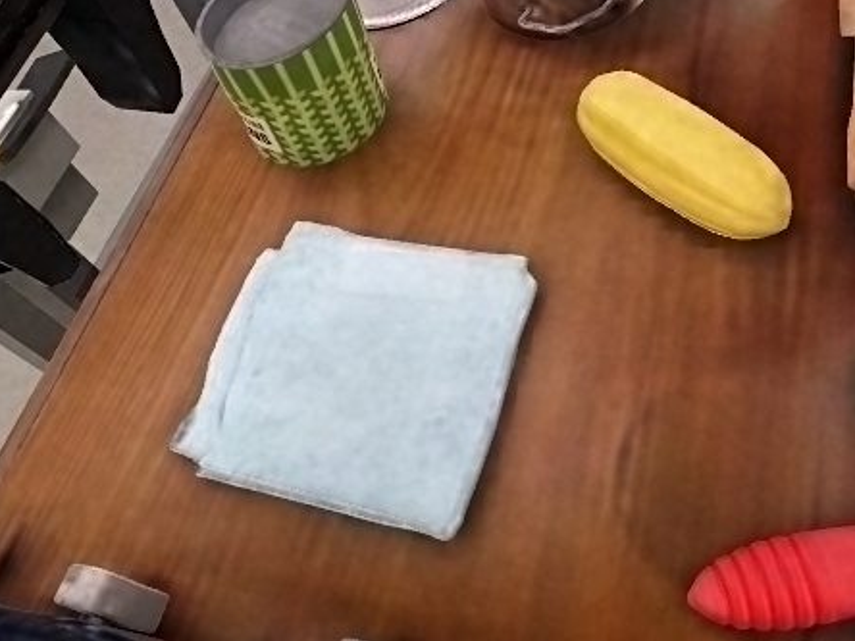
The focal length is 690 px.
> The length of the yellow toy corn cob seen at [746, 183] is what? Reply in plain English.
Estimated 87 mm.
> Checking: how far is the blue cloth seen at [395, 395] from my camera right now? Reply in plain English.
Roughly 230 mm from the viewpoint.
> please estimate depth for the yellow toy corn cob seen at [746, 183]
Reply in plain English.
About 217 mm from the camera.
